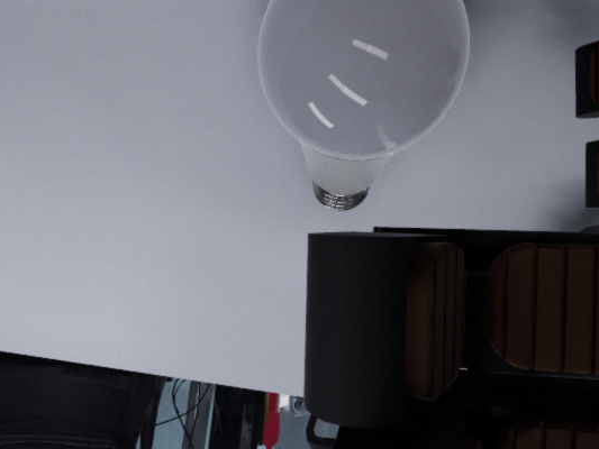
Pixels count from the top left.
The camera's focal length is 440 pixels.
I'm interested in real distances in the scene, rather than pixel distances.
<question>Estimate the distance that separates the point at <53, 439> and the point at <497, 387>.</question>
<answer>1290 millimetres.</answer>
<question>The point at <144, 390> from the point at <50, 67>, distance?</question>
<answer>1269 millimetres.</answer>
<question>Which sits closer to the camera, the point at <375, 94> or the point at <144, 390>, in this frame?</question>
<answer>The point at <375, 94>.</answer>
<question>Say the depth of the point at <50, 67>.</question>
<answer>168 millimetres.</answer>
